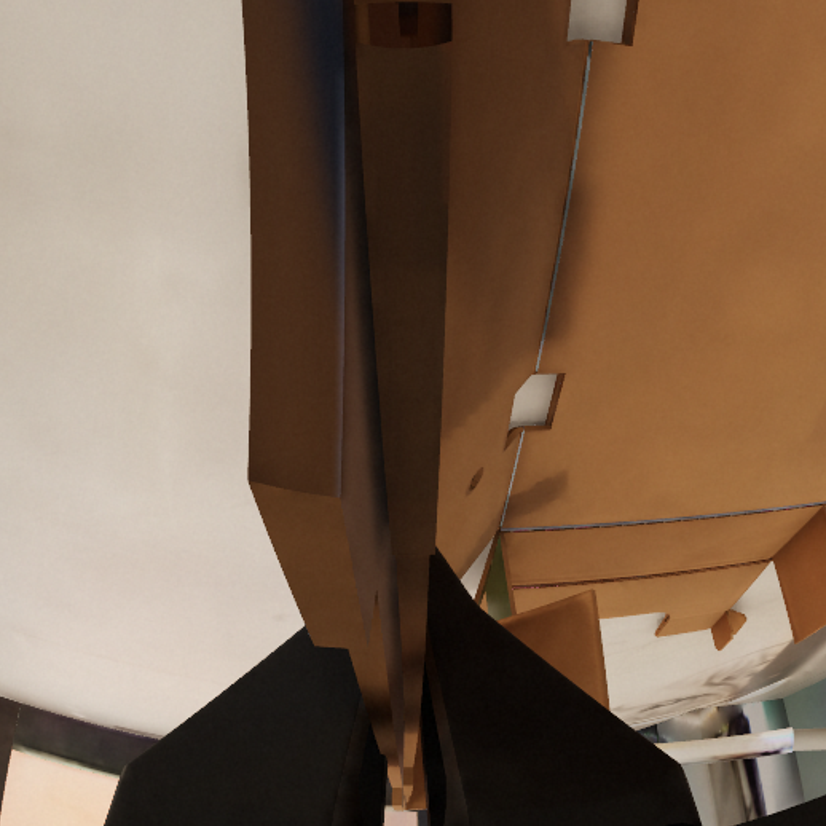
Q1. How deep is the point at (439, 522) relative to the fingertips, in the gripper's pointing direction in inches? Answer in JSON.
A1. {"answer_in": 3.7}

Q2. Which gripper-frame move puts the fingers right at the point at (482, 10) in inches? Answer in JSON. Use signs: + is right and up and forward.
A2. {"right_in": 0.6, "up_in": 4.2, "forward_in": 1.3}

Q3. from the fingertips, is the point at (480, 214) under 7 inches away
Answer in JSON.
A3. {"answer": true}

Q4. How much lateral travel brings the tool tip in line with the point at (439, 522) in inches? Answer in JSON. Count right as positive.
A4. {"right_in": 0.5}

